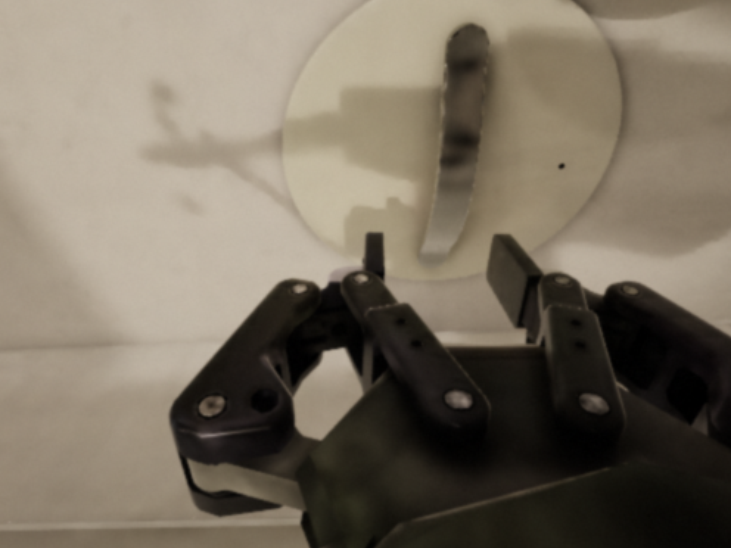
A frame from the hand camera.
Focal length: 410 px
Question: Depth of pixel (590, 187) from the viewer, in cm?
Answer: 26.6

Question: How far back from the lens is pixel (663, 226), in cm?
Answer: 29.6

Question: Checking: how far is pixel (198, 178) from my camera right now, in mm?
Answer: 268

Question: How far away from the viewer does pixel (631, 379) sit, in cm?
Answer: 12.2

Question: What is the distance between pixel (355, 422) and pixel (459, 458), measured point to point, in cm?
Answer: 2.1

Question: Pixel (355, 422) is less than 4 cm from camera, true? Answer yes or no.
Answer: no

